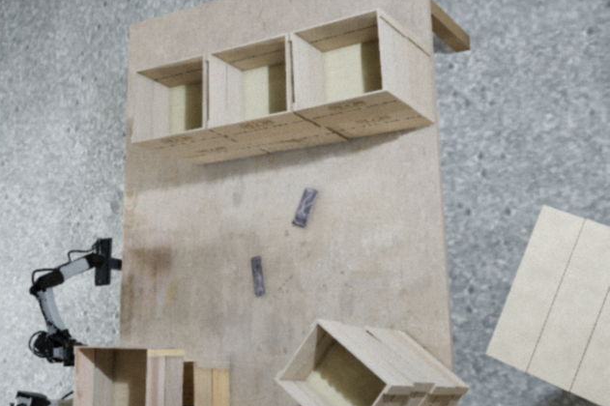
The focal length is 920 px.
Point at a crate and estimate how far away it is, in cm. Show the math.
Pixel: (266, 101)
Endpoints: (243, 44), (266, 138)
Span in the image = √((266 - 243)² + (138 - 44)²) = 97 px
Real span ≈ 36.5 cm
Distance = focal length × real span / span in the image = 920 × 36.5 / 97 = 346.2 cm
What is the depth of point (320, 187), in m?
3.595
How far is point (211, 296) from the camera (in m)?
3.757
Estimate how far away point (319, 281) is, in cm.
350.5
